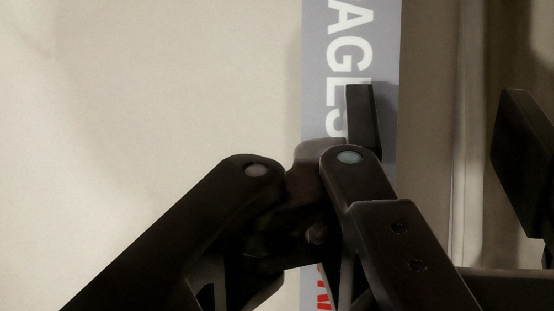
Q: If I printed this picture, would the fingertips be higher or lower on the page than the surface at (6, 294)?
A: higher
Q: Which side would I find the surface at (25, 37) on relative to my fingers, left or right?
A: left
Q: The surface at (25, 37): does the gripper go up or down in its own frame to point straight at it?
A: down
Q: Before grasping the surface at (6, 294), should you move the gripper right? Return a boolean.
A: false
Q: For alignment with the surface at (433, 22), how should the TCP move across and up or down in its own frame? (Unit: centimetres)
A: right: 0.7 cm, then up: 1.2 cm
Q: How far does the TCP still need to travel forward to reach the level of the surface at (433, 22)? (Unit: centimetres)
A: 4.7 cm
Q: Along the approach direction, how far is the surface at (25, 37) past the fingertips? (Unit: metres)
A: 0.126 m
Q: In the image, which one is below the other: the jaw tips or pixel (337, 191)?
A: pixel (337, 191)
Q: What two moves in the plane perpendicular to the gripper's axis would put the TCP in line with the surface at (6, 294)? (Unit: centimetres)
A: left: 19.2 cm, then down: 15.4 cm
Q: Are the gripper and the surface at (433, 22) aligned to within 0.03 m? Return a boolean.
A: true
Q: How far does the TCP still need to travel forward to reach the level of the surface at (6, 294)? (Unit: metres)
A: 0.098 m
